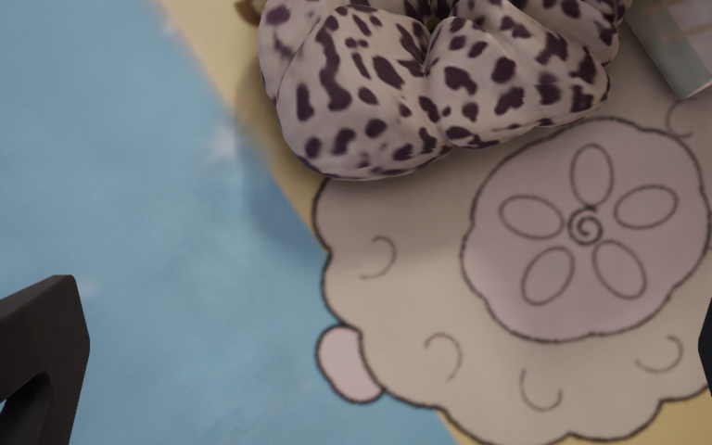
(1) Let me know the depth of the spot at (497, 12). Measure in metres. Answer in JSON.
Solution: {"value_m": 0.162}
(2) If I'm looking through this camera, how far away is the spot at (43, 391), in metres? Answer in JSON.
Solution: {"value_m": 0.102}
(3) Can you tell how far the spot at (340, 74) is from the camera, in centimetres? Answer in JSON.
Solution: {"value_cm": 16.5}
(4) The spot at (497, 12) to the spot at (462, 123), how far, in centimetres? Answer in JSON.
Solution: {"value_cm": 2.4}
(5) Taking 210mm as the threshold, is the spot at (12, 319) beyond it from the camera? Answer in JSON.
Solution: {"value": false}
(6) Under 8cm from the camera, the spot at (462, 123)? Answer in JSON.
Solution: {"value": false}
